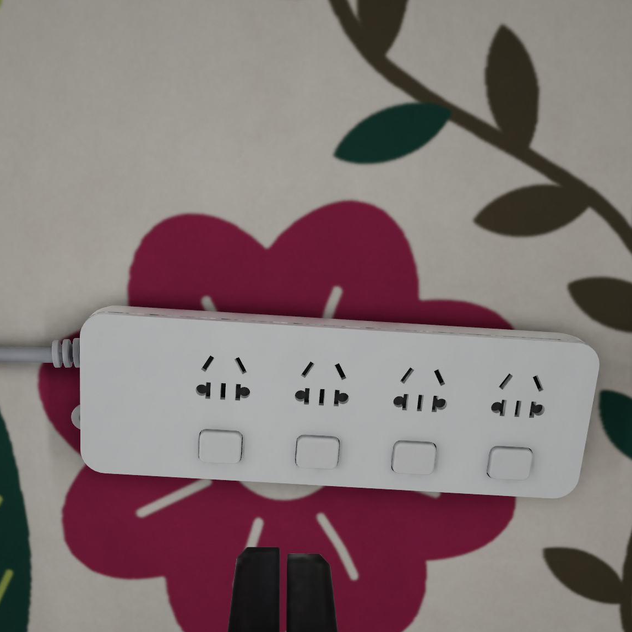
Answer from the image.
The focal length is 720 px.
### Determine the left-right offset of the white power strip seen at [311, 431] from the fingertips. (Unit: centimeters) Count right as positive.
+1.4

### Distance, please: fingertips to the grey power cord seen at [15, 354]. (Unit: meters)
0.182

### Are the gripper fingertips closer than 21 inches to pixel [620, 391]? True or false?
True

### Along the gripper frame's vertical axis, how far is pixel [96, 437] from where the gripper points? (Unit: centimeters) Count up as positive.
-1.1

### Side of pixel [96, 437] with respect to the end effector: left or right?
left

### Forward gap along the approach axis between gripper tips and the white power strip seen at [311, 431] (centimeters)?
12.4

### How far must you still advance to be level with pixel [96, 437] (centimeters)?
12.4

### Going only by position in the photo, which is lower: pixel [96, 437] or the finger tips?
The finger tips

